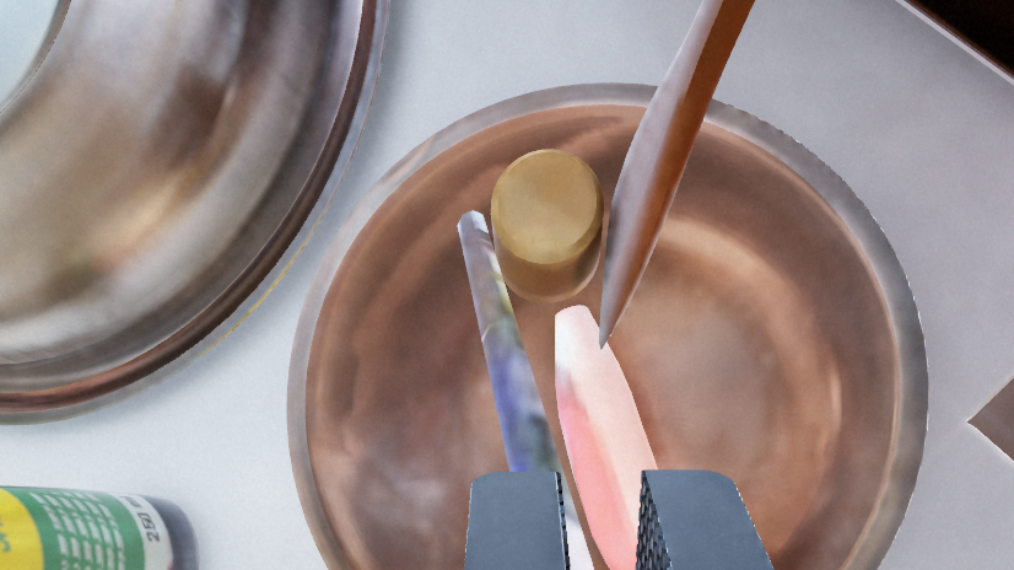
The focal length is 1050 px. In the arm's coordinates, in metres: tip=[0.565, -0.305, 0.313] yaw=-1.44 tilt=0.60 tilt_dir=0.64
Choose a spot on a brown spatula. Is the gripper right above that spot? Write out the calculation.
Brown spatula: at (722, 20)
Going straight down, the gripper lands at: (780, 532)
Gap right in the picture ≈ 0.001 m
Gap up in the picture ≈ 0.099 m
Picture right, in the arm's axes = (cos(yaw), sin(yaw)) = (cos(-1.44), sin(-1.44)) = (0.130, -0.991)
Picture up, in the arm's axes = (-sin(yaw), cos(yaw)) = (0.991, 0.130)
Move = gap right · picture right + gap up · picture up = 0.001 · (0.130, -0.991) + 0.099 · (0.991, 0.130) = (0.098, 0.012) m
Target = tip + move = (0.565, -0.305) + (0.098, 0.012) = (0.663, -0.293) m
Length of the move = √(0.098² + 0.012²) = 0.099 m
Lined up (within 0.02 m)? 0.099 ≥ 0.02, so no
